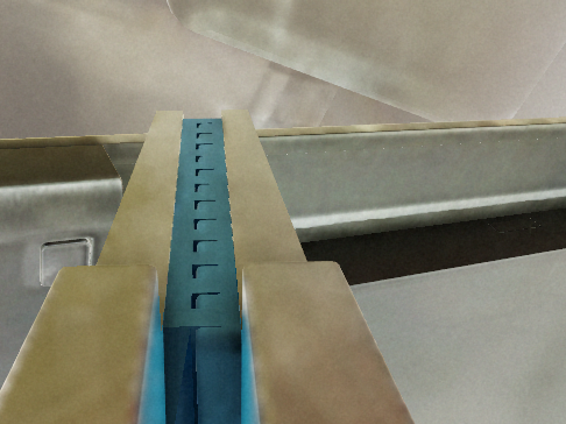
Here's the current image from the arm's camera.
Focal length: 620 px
The gripper's remaining advance to be level with the point at (531, 277) is 11.6 centimetres.
To aim the arm at the point at (531, 277), jog it 12.3 centimetres right and 9.1 centimetres down.
The left/right displacement of the point at (552, 128) relative to the tool tip is 12.7 centimetres right.
